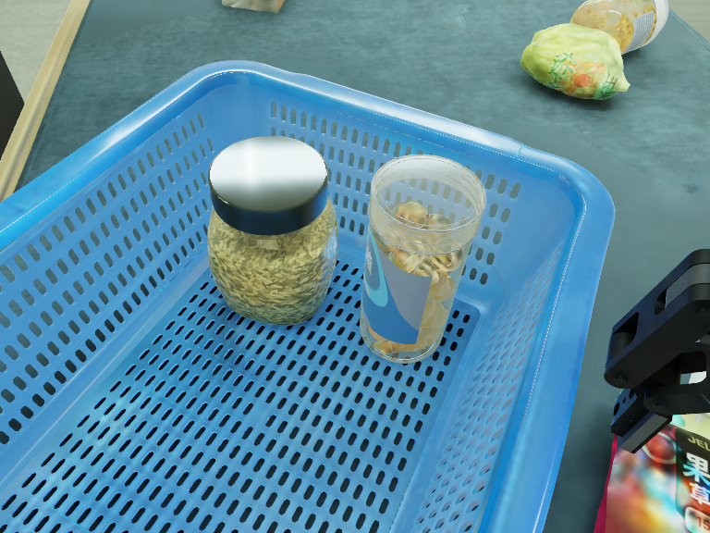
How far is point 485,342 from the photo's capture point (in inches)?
13.04

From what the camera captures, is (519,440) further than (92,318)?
No

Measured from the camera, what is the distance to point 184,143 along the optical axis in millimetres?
336

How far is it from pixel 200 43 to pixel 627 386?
21.21 inches

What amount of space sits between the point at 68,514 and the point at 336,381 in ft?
0.50

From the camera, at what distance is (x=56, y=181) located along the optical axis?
27.3cm

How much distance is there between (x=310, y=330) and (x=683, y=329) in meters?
0.21

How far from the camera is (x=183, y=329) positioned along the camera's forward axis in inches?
13.33

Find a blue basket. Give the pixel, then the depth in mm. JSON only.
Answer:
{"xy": [512, 332], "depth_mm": 295}

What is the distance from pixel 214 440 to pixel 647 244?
1.121 feet

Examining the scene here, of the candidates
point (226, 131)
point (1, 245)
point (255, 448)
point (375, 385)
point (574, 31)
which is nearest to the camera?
point (1, 245)

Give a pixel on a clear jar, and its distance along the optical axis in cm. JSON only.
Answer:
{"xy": [400, 314], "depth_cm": 28.9}

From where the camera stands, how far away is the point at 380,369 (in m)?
0.33

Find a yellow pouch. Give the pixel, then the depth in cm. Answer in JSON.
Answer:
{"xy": [581, 57], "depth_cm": 51.6}

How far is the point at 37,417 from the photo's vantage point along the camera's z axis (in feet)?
0.94

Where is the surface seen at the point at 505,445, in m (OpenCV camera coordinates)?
(0.056, 0.067, 0.203)

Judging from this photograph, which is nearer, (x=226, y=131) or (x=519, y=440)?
(x=519, y=440)

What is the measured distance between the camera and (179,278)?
35.9cm

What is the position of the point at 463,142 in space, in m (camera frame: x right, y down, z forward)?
(0.062, -0.072, 0.313)

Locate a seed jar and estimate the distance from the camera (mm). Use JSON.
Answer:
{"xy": [302, 266], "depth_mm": 300}

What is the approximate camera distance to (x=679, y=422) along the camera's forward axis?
11.57 inches
